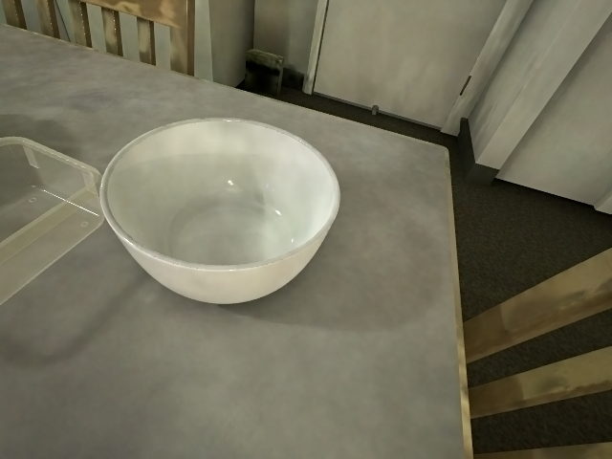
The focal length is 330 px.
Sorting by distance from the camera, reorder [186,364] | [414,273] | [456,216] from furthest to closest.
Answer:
[456,216], [414,273], [186,364]

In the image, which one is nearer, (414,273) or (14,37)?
(414,273)

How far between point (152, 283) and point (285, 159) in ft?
0.486

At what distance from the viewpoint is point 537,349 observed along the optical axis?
1134 millimetres

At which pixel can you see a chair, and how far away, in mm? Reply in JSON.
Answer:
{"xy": [493, 329], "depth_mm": 354}

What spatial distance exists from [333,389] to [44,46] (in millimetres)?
609

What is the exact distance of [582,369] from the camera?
10.51 inches

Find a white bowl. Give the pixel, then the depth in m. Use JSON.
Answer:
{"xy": [241, 186], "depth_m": 0.310}

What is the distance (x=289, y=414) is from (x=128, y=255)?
0.571 ft

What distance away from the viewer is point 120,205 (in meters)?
0.220

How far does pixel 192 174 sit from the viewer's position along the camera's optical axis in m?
0.289

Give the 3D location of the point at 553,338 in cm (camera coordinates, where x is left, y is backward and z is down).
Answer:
(-88.9, -117.6, 39.0)

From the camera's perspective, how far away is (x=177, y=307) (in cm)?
24.2

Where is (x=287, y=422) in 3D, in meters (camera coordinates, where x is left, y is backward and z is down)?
(0.012, -0.203, 0.120)

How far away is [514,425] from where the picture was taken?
953 mm

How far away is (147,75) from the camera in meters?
0.470

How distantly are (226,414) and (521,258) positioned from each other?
1.577 meters

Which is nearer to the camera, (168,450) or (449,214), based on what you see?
(168,450)

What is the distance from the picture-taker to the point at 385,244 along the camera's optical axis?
1.043 feet
